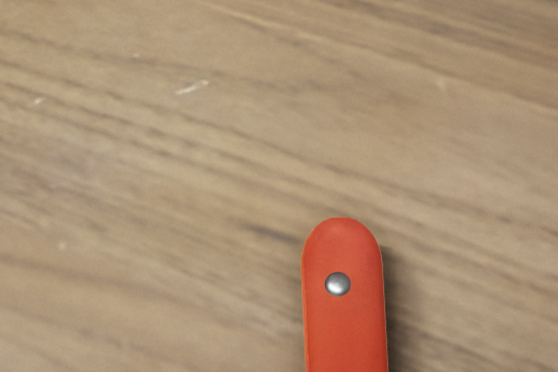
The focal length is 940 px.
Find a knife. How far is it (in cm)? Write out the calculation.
Location: (344, 247)
Opposite edges: (303, 331), (386, 326)
Size in the image = √((386 - 303)² + (331 - 326)²) = 83 px
Actual size ≈ 1.7 cm
Distance = focal length × actual size / size in the image = 940 × 1.7 / 83 = 19.3 cm
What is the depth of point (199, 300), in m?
0.226
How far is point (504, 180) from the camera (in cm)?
23.5
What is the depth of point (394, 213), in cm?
23.3
